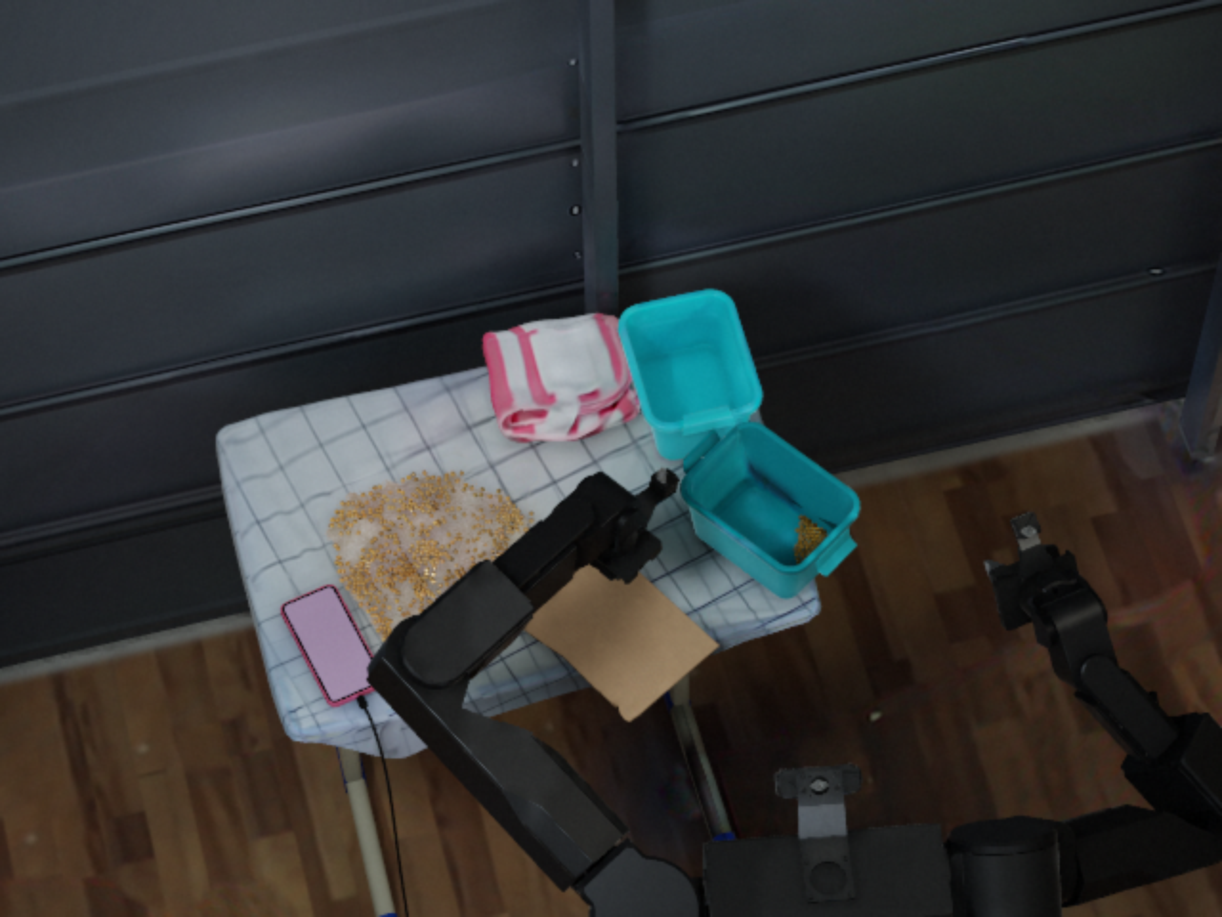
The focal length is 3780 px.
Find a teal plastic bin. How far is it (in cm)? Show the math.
Pixel: (730, 495)
Edges: (691, 450), (839, 561)
Size in the image = √((839 - 691)² + (561 - 450)²) = 185 px
Physical size ≈ 22.9 cm
Depth = focal length · physical size / size in the image = 3780 · 22.9 / 185 = 467.9 cm
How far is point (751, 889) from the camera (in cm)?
409.0
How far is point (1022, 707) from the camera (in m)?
5.373
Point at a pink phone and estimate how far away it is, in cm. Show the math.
Pixel: (331, 621)
Edges: (305, 659), (360, 630)
Size in the image = √((360 - 305)² + (659 - 630)²) = 62 px
Physical size ≈ 7.5 cm
Depth = focal length · physical size / size in the image = 3780 · 7.5 / 62 = 457.3 cm
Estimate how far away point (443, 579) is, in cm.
460.5
